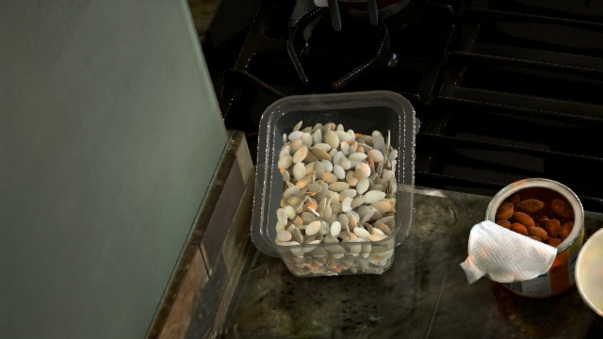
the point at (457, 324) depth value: 5.8 feet.
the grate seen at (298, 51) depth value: 7.1 feet.
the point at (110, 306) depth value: 5.2 feet.
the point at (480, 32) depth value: 7.2 feet.
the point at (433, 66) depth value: 7.0 feet.
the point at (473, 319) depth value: 5.8 feet.
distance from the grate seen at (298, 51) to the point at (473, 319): 1.7 feet.
